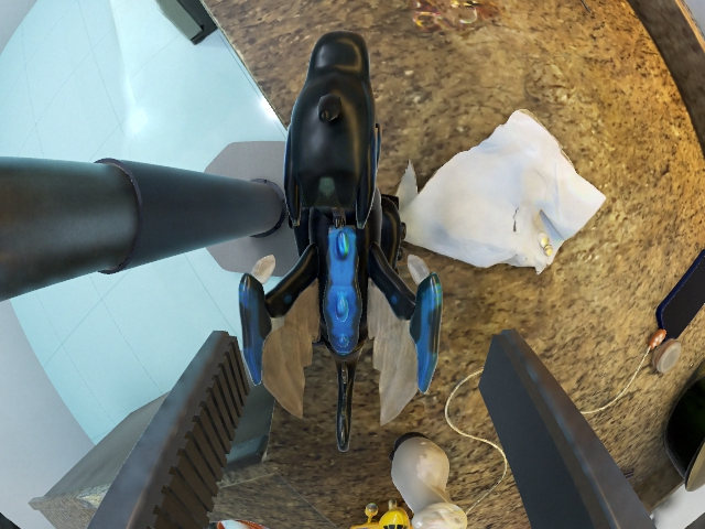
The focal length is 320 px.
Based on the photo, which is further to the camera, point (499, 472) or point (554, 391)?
point (499, 472)

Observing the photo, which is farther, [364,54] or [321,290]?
[321,290]

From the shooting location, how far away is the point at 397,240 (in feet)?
0.737

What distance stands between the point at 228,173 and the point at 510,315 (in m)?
1.085

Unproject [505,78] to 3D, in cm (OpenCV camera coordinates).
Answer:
(15.1, -18.3, 25.7)

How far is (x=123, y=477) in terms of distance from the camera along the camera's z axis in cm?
3.6

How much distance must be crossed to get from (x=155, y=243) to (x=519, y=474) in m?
0.512

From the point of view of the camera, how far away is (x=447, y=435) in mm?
328

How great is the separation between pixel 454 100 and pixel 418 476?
0.355m

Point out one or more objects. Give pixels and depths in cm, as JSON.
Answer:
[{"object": "crumpled white paper", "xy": [463, 194], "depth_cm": 27.8}, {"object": "dark blue smartphone", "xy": [671, 312], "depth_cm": 27.4}, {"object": "black toy dragon", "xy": [336, 252], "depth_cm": 19.8}]

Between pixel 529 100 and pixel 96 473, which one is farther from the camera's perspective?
pixel 96 473

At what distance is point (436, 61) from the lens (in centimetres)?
26.0

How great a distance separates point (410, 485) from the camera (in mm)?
251

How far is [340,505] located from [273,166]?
103.1cm

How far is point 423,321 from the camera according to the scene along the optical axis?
16.8 centimetres

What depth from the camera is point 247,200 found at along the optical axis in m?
0.783

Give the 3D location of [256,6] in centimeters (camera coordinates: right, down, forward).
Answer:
(-10.3, -27.5, 25.6)

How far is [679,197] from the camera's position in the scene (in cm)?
25.9
